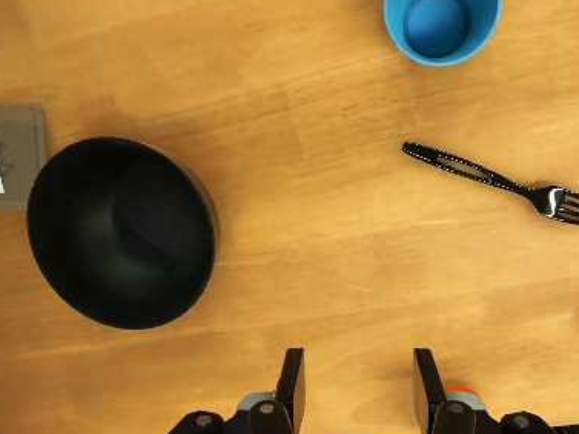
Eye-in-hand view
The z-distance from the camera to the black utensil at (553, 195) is 38 cm.
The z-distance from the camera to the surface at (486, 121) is 39 cm.
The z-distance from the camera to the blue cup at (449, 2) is 38 cm.
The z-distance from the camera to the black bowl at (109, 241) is 50 cm.
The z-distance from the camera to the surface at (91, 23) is 46 cm.
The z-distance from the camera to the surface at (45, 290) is 55 cm.
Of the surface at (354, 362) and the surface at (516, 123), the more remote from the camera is the surface at (354, 362).
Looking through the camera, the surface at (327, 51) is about 42 cm away.
